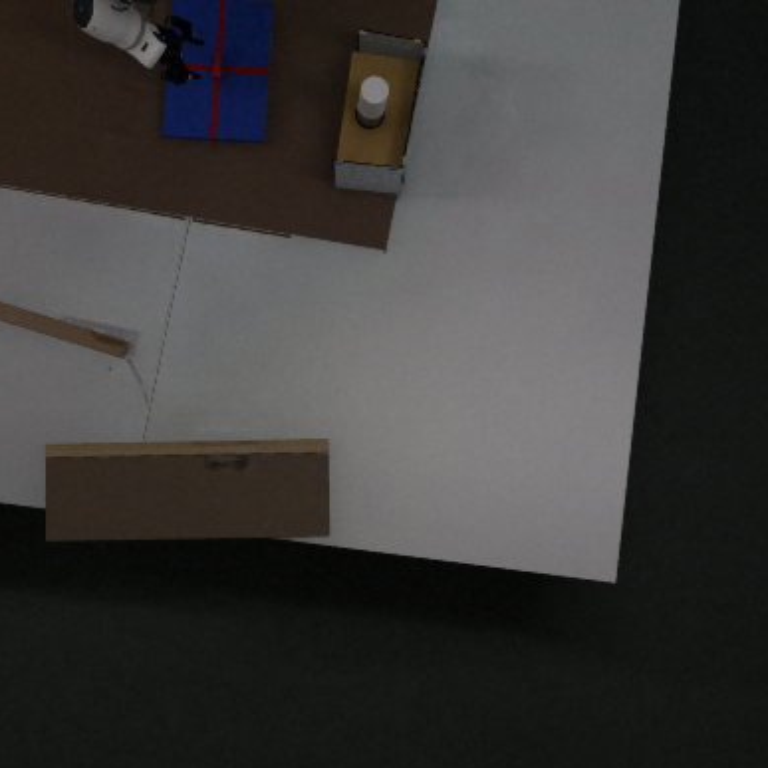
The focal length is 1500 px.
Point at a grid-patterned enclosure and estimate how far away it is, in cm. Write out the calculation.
Pixel: (385, 153)
Edges: (365, 190), (394, 36)
Size in the image = √((394 - 365)² + (190 - 36)²) = 157 px
Real size ≈ 34.9 cm
Depth = focal length × real size / size in the image = 1500 × 34.9 / 157 = 333.4 cm
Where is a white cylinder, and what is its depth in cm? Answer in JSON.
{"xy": [374, 88], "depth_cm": 314.4}
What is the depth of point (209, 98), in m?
3.437
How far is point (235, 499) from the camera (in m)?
3.376
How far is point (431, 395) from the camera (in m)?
3.398
